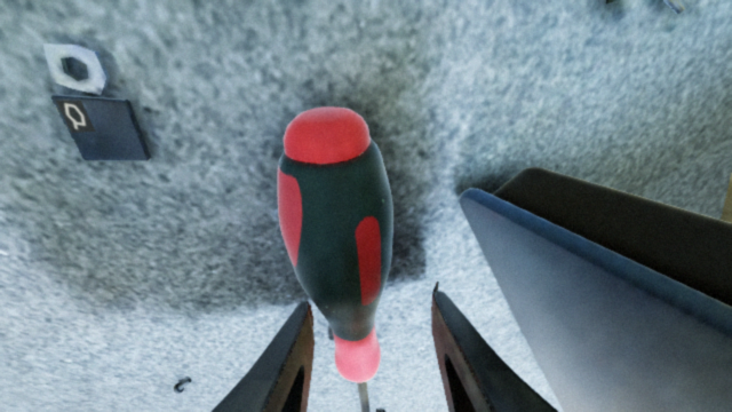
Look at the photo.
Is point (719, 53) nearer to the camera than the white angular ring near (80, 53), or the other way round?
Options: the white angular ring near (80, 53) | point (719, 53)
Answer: the white angular ring near (80, 53)
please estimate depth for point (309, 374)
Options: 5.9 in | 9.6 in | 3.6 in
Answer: 3.6 in
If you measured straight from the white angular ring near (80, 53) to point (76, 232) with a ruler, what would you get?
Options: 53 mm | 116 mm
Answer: 53 mm
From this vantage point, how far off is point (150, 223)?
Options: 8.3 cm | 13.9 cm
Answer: 8.3 cm
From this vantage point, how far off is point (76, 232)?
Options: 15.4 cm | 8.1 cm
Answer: 8.1 cm
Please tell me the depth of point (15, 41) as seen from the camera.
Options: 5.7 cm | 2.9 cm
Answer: 5.7 cm
